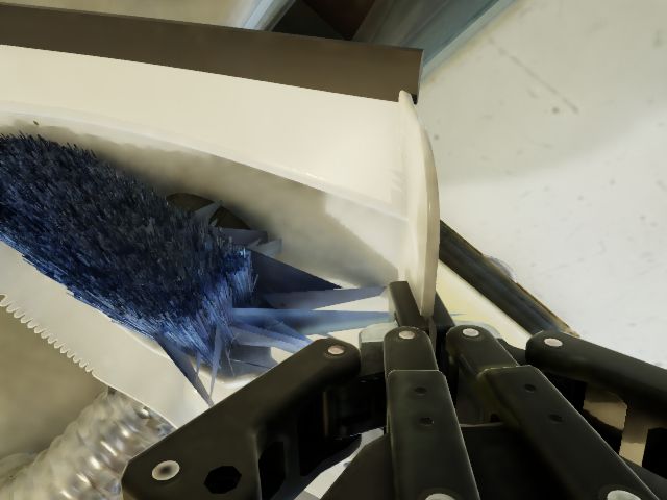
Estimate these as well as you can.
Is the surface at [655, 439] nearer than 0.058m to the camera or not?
no

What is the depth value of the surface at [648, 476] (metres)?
0.080m

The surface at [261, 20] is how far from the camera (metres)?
0.346m

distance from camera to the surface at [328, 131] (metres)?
0.132m

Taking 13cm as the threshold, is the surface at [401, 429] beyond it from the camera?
no

